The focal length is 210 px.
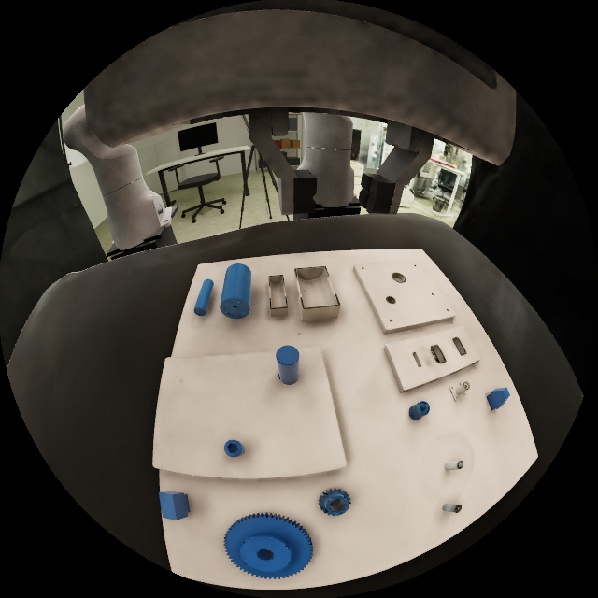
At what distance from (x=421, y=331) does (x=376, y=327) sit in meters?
0.057

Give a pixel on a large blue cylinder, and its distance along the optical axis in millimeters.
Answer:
(233, 278), 216 millimeters

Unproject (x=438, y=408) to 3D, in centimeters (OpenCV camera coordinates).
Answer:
(12.9, 10.2, 14.3)

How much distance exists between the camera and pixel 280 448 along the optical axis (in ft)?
0.395

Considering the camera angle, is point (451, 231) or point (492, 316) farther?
point (451, 231)

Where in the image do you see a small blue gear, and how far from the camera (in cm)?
(325, 497), 9.5 cm

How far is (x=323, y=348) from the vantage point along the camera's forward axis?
0.195m

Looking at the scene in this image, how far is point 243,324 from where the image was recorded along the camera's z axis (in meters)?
0.214

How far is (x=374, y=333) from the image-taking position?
20.6cm

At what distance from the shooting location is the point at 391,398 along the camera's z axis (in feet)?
0.513

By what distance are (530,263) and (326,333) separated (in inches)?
40.90

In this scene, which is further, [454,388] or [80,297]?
[80,297]

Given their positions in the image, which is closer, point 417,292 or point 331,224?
point 417,292

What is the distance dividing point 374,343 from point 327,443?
0.110 meters

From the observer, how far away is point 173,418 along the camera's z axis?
128mm

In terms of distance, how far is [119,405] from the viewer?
0.462 ft

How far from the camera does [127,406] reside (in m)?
0.143

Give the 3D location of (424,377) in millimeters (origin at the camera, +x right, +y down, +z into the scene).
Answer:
(116, 73, 158)

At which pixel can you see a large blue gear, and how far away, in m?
(257, 525), 0.078 m

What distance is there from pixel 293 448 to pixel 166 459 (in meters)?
0.102
